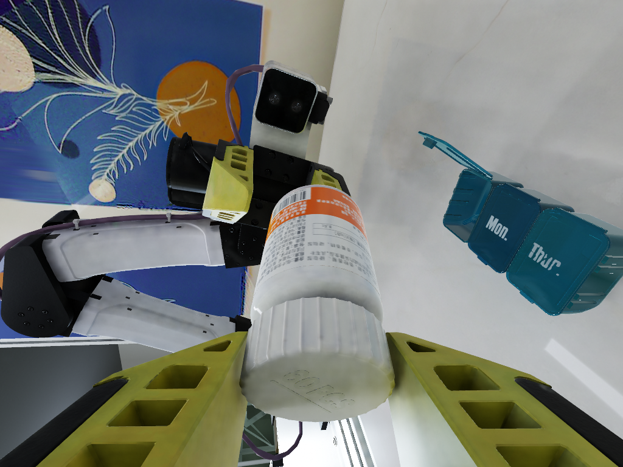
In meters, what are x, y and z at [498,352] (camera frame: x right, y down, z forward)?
(0.111, 0.071, 0.176)

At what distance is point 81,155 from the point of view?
0.594m

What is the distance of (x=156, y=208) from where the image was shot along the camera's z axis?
66.8cm

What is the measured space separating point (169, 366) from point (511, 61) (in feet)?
0.761

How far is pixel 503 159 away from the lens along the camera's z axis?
0.180 m

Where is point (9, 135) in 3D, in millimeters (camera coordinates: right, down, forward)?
(-569, -185, 557)

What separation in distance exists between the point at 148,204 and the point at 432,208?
0.626 meters

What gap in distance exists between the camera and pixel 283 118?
235mm

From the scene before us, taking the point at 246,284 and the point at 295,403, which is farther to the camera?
the point at 246,284

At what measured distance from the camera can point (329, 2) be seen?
56.2 cm

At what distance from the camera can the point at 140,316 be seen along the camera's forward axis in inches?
15.10

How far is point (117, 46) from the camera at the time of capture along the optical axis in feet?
1.739

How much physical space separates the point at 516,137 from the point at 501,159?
14mm

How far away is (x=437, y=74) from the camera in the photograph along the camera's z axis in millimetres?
247

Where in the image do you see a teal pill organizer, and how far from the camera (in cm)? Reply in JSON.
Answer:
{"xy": [586, 263], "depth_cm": 11.1}

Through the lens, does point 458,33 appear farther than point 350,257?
Yes

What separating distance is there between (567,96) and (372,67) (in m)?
0.277

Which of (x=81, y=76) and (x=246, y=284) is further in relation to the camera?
(x=246, y=284)
